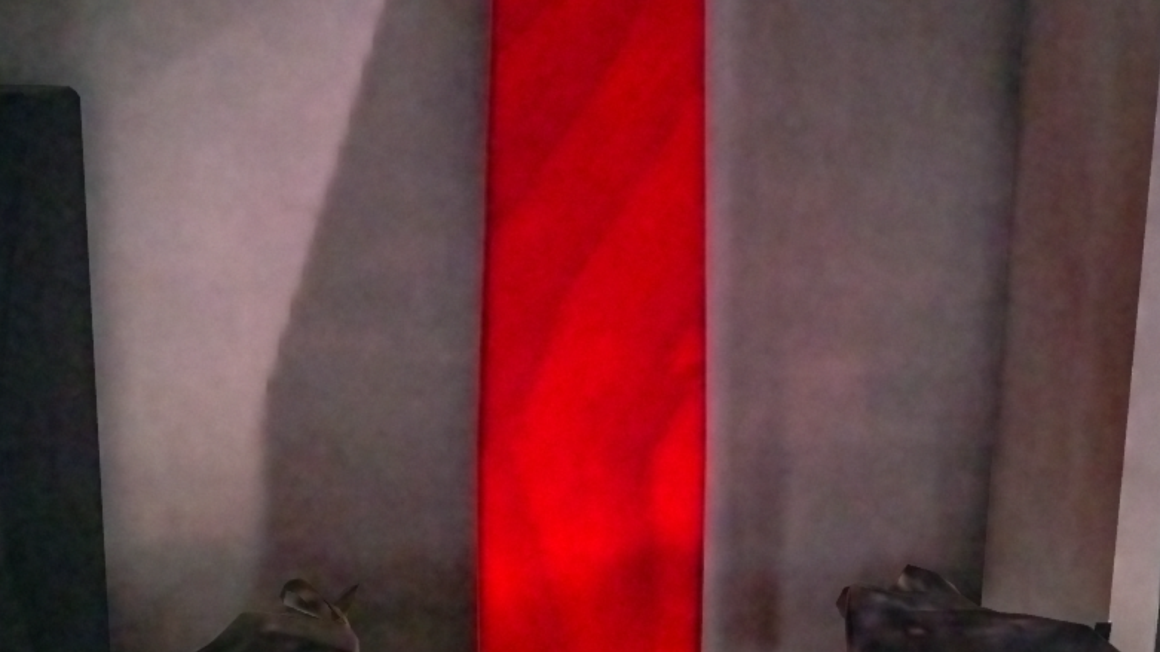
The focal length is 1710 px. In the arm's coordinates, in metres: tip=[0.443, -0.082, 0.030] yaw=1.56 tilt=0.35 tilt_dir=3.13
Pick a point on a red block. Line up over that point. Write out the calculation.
Red block: pixel (566, 380)
Where the gripper would land: (607, 589)
Gap right in the picture ≈ -0.003 m
Gap up in the picture ≈ 0.013 m
Picture right, in the arm's axes = (cos(yaw), sin(yaw)) = (cos(1.56), sin(1.56)) = (0.011, 1.000)
Picture up, in the arm's axes = (-sin(yaw), cos(yaw)) = (-1.000, 0.011)
Move = gap right × picture right + gap up × picture up = -0.003 × (0.011, 1.000) + 0.013 × (-1.000, 0.011) = (-0.013, -0.003) m
Goal = tip + move = (0.443, -0.082) + (-0.013, -0.003) = (0.430, -0.085) m
Distance to move = √((-0.013)² + (-0.003)²) = 0.013 m
Lined up to begin with (within 0.02 m)? 0.013 < 0.02, so yes
